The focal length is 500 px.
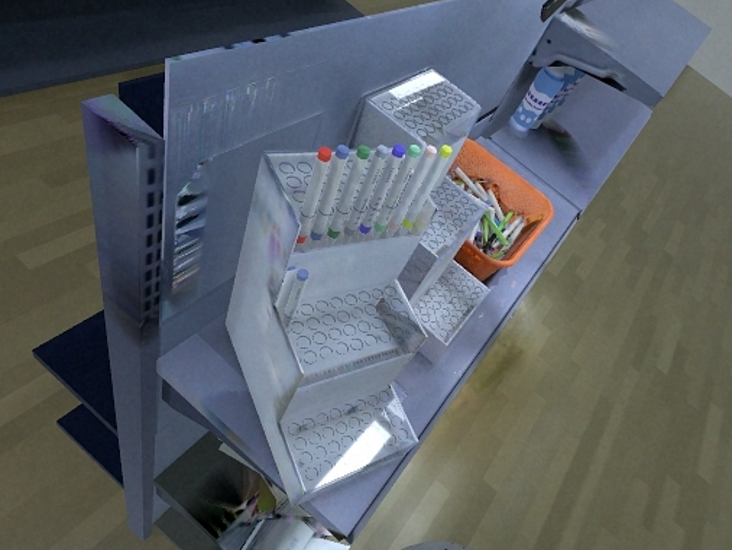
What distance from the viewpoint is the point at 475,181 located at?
0.993 metres

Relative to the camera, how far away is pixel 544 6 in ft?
1.526

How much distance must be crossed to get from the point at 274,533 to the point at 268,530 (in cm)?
1.2

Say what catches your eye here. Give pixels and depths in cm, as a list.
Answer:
- white marker (317,184): 40.2 cm

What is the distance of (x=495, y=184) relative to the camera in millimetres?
979

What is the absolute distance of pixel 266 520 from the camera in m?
0.968

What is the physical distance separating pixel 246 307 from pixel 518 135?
3.010ft

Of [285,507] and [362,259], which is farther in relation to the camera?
[285,507]

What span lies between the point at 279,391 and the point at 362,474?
0.532 feet

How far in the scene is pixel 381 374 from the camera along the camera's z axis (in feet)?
1.899

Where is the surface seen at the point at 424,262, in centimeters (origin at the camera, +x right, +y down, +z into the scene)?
(7.7, -1.5, 63.5)

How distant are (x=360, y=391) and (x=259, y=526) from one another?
1.742ft

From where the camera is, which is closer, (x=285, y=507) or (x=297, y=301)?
(x=297, y=301)

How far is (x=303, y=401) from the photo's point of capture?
53.6cm

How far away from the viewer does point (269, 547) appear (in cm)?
94.2

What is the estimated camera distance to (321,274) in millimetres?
498

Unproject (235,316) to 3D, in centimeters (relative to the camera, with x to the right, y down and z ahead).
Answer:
(-15.7, 5.1, 63.3)

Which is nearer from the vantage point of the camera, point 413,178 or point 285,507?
point 413,178
